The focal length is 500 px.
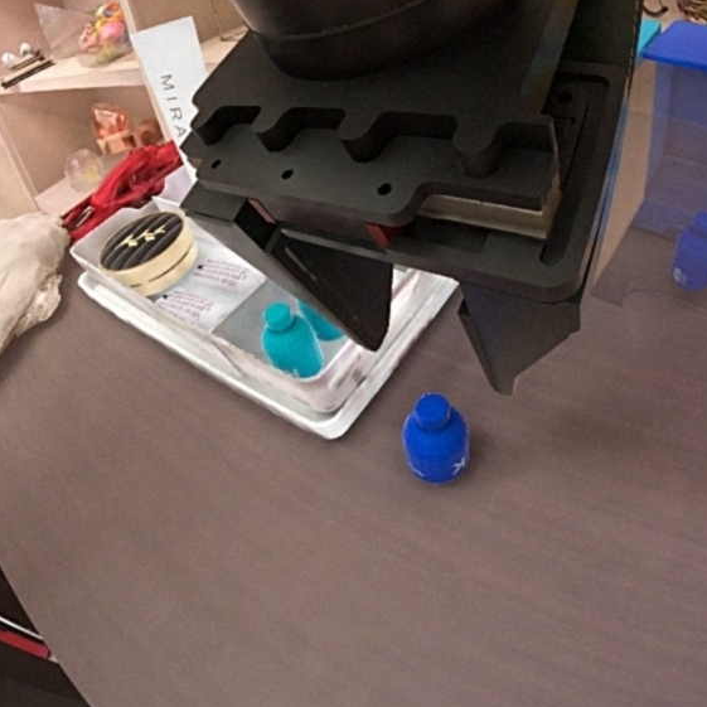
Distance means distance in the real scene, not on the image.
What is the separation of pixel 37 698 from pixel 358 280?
1.137 feet

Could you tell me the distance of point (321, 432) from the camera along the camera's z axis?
0.748 feet

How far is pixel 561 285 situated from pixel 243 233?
2.97 inches

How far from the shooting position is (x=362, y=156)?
74 mm

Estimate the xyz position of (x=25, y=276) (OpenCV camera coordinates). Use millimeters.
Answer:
(-259, -48, 336)

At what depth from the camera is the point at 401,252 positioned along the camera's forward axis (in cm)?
8.0

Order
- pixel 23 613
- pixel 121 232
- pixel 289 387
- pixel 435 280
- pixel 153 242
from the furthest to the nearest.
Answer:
pixel 23 613
pixel 121 232
pixel 153 242
pixel 435 280
pixel 289 387

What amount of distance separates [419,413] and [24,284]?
0.325 m

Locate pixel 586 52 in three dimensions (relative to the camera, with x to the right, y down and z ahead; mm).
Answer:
(51, -62, 85)

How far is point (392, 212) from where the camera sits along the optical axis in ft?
0.226

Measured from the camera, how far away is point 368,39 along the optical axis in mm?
68

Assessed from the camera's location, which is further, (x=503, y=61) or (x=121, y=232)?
(x=121, y=232)

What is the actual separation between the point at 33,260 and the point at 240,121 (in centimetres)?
34.7

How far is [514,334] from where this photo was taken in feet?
0.307

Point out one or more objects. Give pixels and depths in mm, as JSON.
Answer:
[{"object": "black round compact", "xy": [163, 258], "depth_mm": 313}, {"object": "white bag", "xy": [4, 291], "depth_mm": 324}, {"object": "blue container", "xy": [425, 446], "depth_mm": 190}]

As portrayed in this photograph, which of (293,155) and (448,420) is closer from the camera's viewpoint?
(293,155)

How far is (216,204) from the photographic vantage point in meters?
0.114

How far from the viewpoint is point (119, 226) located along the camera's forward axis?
357mm
